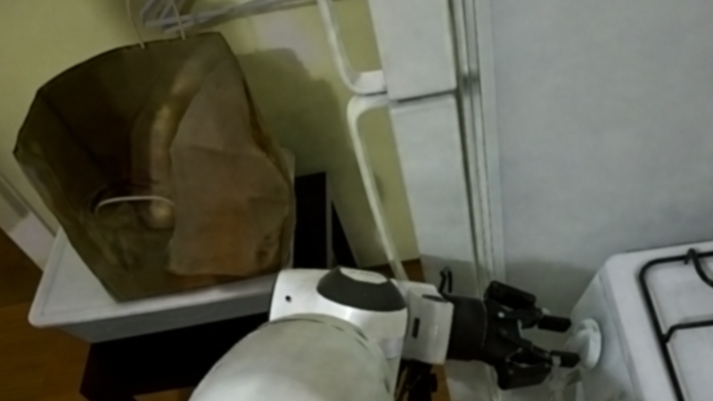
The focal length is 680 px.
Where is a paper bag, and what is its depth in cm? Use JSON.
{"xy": [118, 157], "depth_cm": 136.8}
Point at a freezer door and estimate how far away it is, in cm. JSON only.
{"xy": [404, 28], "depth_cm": 62.2}
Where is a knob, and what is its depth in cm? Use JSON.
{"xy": [583, 345], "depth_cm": 81.3}
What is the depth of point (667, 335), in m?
0.733
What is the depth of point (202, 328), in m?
1.507
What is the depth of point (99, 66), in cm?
122.2
